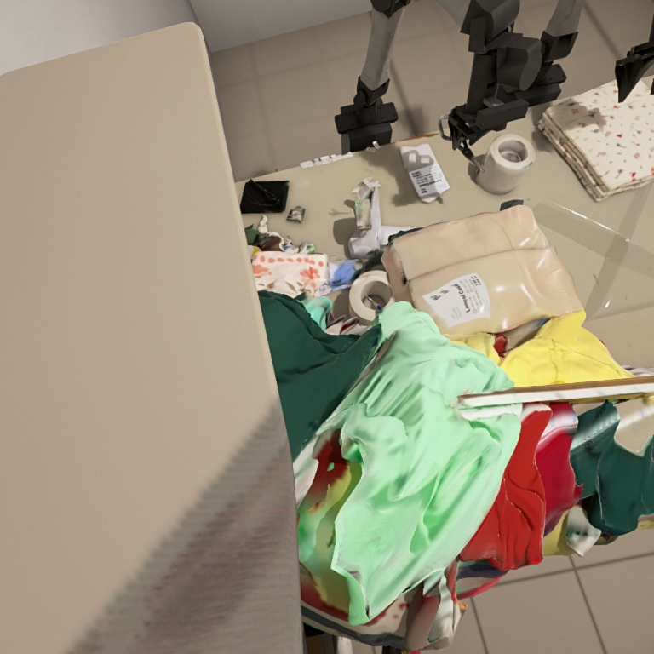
Need the closer of the bagged beige folded sheet seen at (480, 290) and the flat black slab seen at (276, 186) to the camera.
the bagged beige folded sheet
What distance is the spot at (434, 455) from the camera at? I need it in inches.
16.1 in
Determine whether the long wooden stick seen at (532, 391) is located at a distance greater than 45 in from the camera.
no
Estimate depth: the spot at (584, 415). I need it in inches.
23.1 in
How much is the distance from the white tape dispenser seen at (367, 239) to the spot at (280, 380)? I need it in inches.
19.8 in
What's the distance from my viewpoint to the white tape dispenser seen at (367, 239)? I need it in inches.
35.5 in
